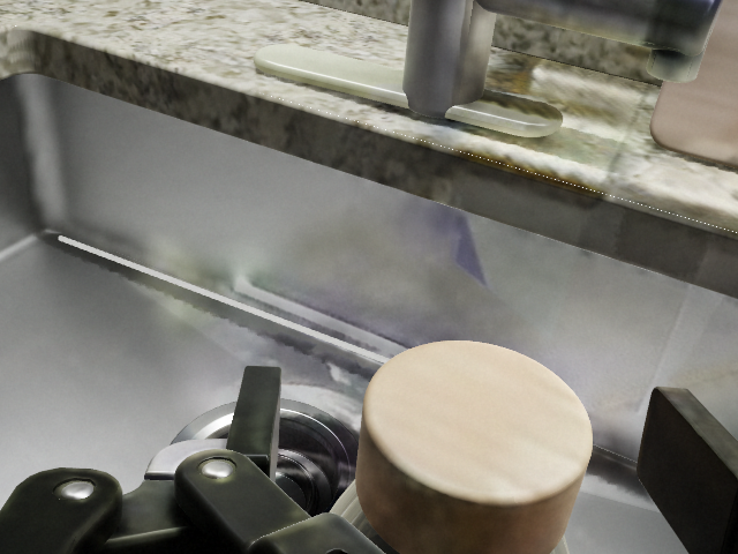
So is the spot at pixel [702, 407] further from the camera than 11 centimeters, would you say? -> yes
So is the spot at pixel [471, 389] further from the camera than 40 centimeters, would you say? -> no
So is the spot at pixel [497, 99] further from the camera than 64 centimeters, would you say? -> no
